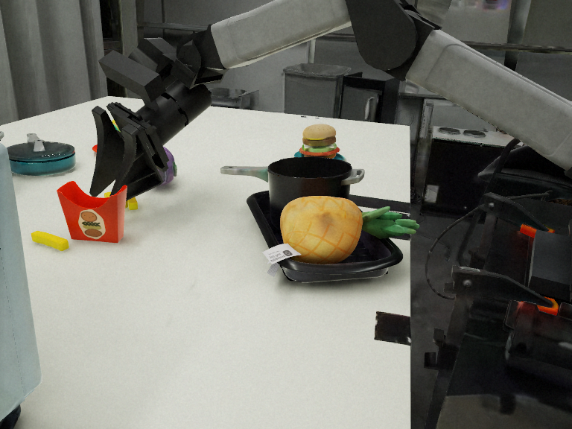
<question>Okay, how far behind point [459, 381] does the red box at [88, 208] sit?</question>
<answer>~176 mm.</answer>
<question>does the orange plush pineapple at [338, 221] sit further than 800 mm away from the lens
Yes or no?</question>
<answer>No.</answer>
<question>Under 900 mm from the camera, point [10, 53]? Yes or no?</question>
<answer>No.</answer>
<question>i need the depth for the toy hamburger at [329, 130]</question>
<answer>~966 mm.</answer>
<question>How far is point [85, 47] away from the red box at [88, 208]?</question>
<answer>~1725 mm.</answer>
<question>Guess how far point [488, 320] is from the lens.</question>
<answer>~505 mm.</answer>
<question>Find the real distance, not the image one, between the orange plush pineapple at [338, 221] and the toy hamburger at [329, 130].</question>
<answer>~456 mm.</answer>
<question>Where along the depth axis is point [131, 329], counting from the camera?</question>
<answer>~461 mm.</answer>
